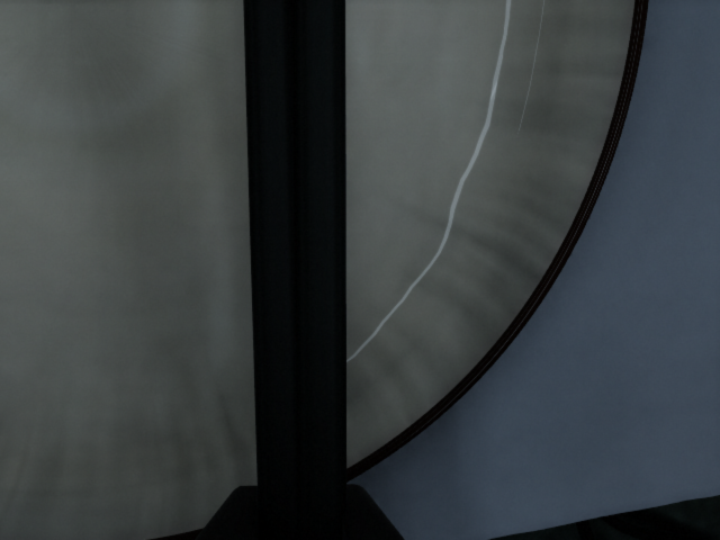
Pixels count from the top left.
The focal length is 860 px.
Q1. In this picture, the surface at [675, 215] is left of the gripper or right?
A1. right

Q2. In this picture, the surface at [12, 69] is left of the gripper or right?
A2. left

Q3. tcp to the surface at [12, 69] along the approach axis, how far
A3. 6.3 cm

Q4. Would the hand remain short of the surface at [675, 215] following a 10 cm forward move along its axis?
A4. no

